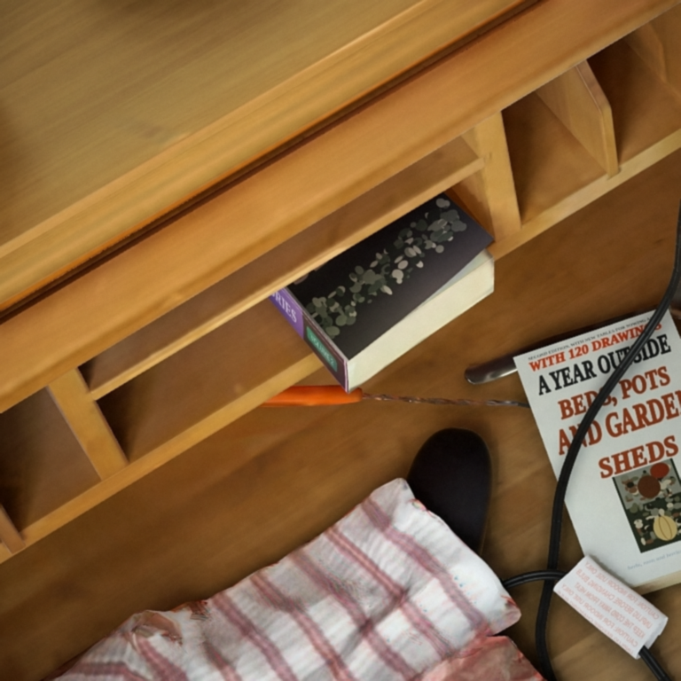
The black cable at (584, 597) is at a depth of 4 ft.
In camera coordinates, the surface at (95, 429) has a depth of 4 ft.
Measured point to point, the surface at (677, 126) and the surface at (353, 111) are 1 ft apart.
Seen from the camera, the surface at (27, 151) lies at a depth of 3 ft.
Looking through the camera, the surface at (353, 111) is about 4 ft away.
Looking at the surface at (161, 105) and the surface at (506, 462), what sits nearer the lens is the surface at (161, 105).
The camera's distance to the surface at (677, 126) comes out to 4 ft.
In camera coordinates, the surface at (334, 309) has a depth of 4 ft.
